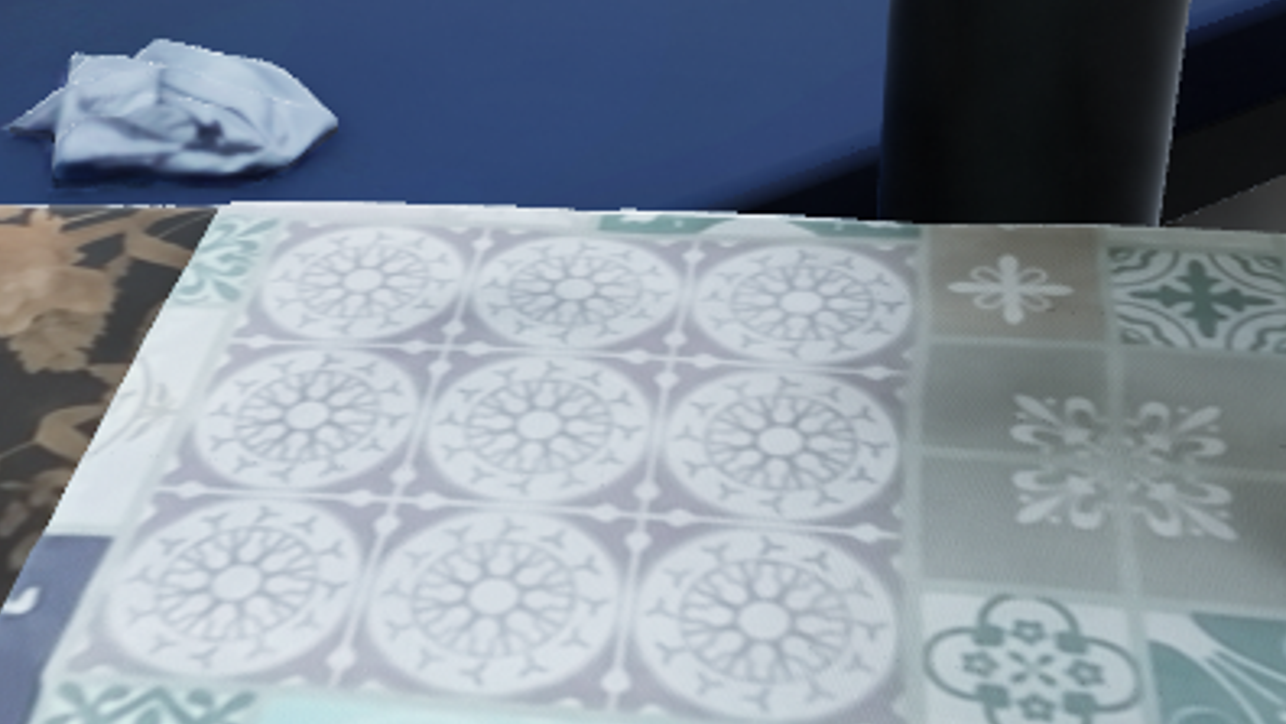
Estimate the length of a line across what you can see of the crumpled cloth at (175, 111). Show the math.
True size ≈ 26.6 cm
Edges: (19, 117), (320, 106)
Size in pixels = √((320 − 19)² + (117 − 106)²) = 301 px
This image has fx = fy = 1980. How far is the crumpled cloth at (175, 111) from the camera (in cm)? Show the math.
Depth = focal length × true size / size in pixels = 1980 × 26.6 / 301 = 175.0 cm
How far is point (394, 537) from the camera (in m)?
0.607
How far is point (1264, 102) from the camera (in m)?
1.875
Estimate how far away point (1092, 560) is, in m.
0.578
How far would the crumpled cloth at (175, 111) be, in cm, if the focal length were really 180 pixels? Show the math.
Depth = focal length × true size / size in pixels = 180 × 26.6 / 301 = 15.9 cm
